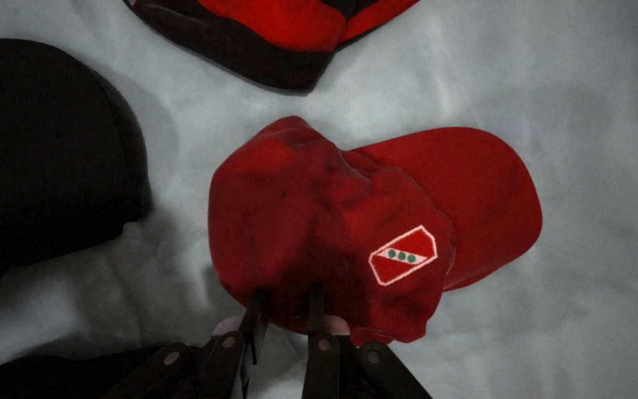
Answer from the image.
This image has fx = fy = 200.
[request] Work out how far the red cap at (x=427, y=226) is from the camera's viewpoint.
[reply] It's roughly 5.9in from the lens.
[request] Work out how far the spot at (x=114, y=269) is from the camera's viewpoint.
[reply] It's roughly 7.6in from the lens.
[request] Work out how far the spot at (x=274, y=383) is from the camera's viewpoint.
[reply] It's roughly 9.0in from the lens.
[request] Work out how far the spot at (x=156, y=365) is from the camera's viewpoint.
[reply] It's roughly 2.8in from the lens.
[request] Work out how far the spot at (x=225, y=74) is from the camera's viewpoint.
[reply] It's roughly 6.8in from the lens.
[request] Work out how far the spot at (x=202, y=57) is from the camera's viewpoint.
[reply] It's roughly 6.6in from the lens.
